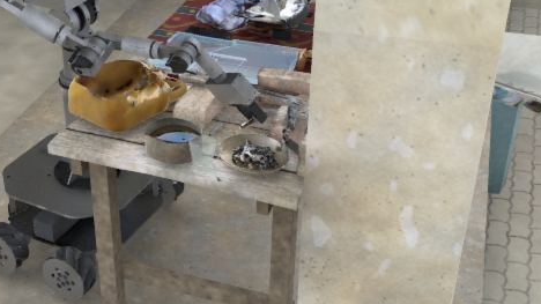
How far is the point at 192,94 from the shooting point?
8.299 feet

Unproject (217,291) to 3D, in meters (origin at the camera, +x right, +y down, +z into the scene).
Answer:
(-0.167, 0.441, 2.652)

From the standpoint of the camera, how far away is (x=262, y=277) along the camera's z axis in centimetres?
311.6

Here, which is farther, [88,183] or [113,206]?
[88,183]

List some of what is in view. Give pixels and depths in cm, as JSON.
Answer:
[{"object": "brick", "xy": [290, 84], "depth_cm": 257.1}, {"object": "round metal pot", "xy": [167, 148], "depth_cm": 228.3}, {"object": "headlight", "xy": [275, 7], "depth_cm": 306.4}, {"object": "yellow cut open container", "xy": [90, 101], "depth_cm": 243.3}]

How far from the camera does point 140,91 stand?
246.7 centimetres

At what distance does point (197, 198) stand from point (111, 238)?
0.957 m

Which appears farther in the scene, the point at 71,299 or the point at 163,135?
the point at 71,299

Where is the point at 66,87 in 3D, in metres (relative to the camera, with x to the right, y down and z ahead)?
(-0.700, -0.222, 2.833)

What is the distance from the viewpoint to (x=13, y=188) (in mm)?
2979

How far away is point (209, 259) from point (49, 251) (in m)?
0.622

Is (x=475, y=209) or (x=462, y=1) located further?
(x=475, y=209)

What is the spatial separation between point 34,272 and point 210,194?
825 millimetres

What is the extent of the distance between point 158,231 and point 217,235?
236 mm

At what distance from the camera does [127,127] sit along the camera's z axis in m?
2.435

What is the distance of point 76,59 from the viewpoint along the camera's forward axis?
7.429ft

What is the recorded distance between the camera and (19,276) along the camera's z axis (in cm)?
306.1

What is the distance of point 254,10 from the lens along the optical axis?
2939 mm
